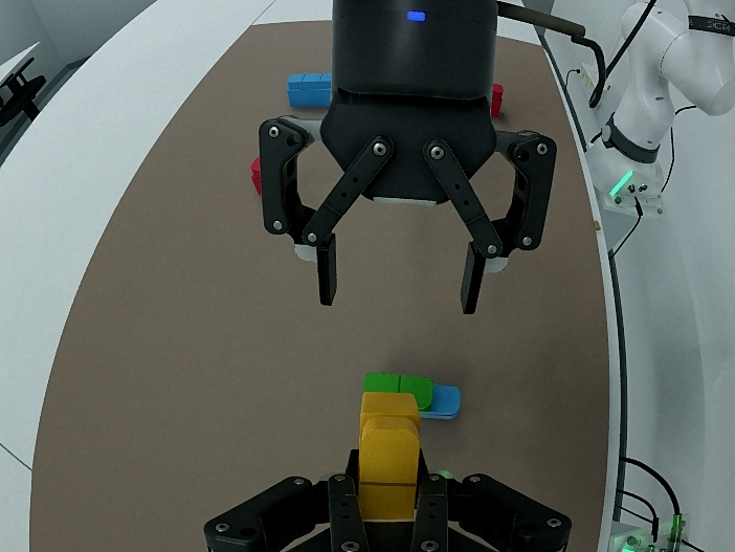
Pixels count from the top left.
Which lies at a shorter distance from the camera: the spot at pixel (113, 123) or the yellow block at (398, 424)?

I'd say the yellow block at (398, 424).

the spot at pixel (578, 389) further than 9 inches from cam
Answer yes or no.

yes

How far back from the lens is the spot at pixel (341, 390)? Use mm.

The depth is 376 millimetres.

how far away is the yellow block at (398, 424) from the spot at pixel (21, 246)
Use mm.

My estimate is 848 millimetres.

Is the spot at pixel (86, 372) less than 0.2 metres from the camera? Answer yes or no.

no

